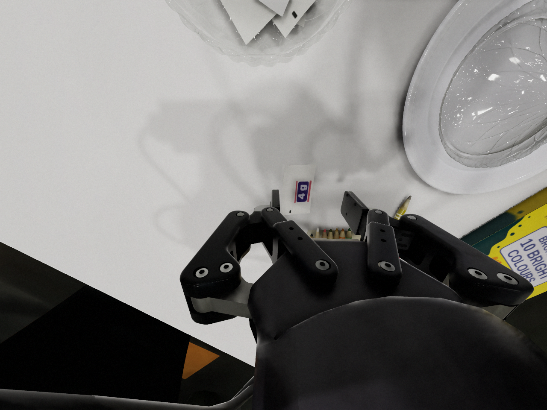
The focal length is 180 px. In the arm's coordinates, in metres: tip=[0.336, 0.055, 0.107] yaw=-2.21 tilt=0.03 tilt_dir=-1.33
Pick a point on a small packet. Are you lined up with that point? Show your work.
Small packet: pixel (293, 201)
Where the gripper would land: (303, 184)
Error right in the picture ≈ -0.010 m
Error up in the picture ≈ -0.021 m
Picture right, in the arm's axes = (cos(yaw), sin(yaw)) = (cos(-2.21), sin(-2.21)) = (-0.597, -0.803)
Picture up, in the arm's axes = (-sin(yaw), cos(yaw)) = (0.803, -0.597)
Move = error right · picture right + error up · picture up = -0.010 · (-0.597, -0.803) + (-0.021) · (0.803, -0.597) = (-0.011, 0.021) m
Target = tip + move = (0.336, 0.055) + (-0.011, 0.021) = (0.325, 0.076) m
Distance to move = √((-0.011)² + 0.021²) = 0.024 m
Lined up (within 0.02 m)? 0.024 ≥ 0.02, so no
